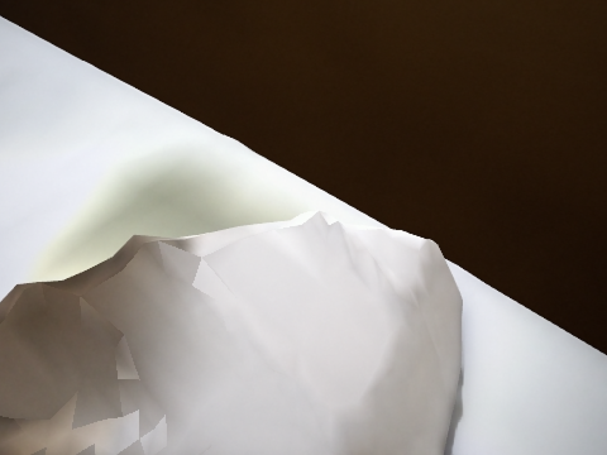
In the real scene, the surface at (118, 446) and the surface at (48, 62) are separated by 35 centimetres, point to point.
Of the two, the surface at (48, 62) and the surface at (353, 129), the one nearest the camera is the surface at (48, 62).
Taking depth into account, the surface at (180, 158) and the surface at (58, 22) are 80 centimetres apart.
